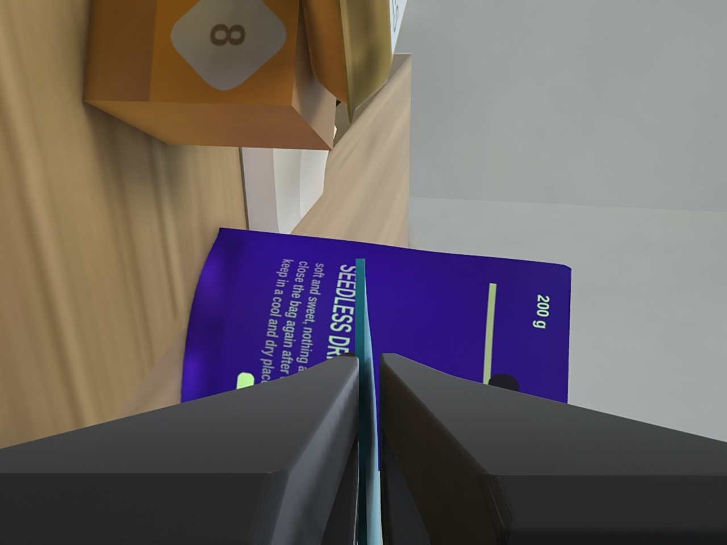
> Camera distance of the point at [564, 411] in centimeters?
5
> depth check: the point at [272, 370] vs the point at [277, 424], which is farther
point at [272, 370]
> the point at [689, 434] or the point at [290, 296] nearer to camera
point at [689, 434]
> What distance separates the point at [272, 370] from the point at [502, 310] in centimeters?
13
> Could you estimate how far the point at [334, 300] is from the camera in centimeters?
35
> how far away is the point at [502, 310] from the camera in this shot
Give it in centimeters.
35
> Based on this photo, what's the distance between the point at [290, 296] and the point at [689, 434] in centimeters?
31
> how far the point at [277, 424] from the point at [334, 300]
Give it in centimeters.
31
